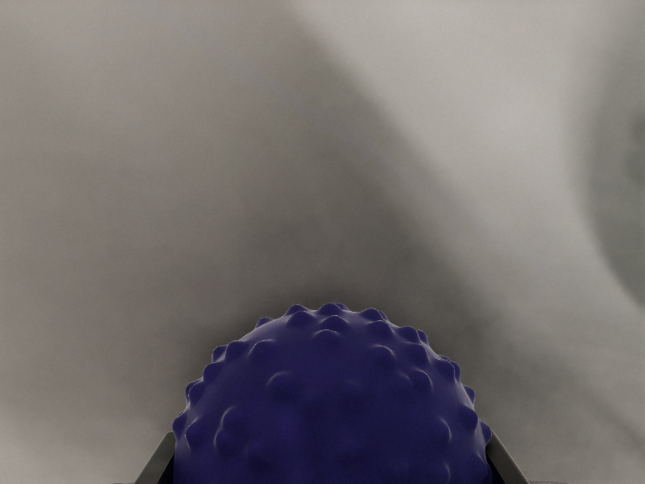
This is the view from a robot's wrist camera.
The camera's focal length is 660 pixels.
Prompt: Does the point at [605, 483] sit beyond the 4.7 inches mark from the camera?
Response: yes

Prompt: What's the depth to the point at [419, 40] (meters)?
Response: 0.185 meters.

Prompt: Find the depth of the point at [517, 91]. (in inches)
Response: Looks like 7.5 inches.

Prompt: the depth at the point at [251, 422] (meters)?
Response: I'd estimate 0.145 meters.

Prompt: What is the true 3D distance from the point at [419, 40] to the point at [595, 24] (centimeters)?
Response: ~5.0 centimeters

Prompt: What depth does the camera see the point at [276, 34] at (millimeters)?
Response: The point at [276, 34] sits about 184 millimeters away.

